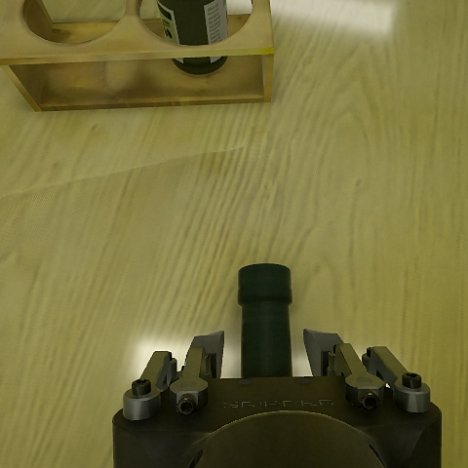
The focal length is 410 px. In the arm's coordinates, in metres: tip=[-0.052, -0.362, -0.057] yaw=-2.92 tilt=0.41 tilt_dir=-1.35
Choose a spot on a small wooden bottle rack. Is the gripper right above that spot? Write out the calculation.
Small wooden bottle rack: at (46, 74)
Where the gripper would land: (263, 337)
Offset right in the image ≈ -0.163 m
Offset up in the image ≈ 0.201 m
Image right, in the arm's axes = (cos(yaw), sin(yaw)) = (cos(-2.92), sin(-2.92)) = (-0.976, -0.220)
Image up, in the arm's axes = (-sin(yaw), cos(yaw)) = (0.220, -0.976)
Move = offset right * image right + offset up * image up = -0.163 * (-0.976, -0.220) + 0.201 * (0.220, -0.976) = (0.203, -0.160) m
New position = tip + move = (-0.052, -0.362) + (0.203, -0.160) = (0.151, -0.522) m
Length of the move = sqrt(0.203^2 + (-0.160)^2) = 0.258 m
Lined up (within 0.02 m)? 0.258 >= 0.02, so no
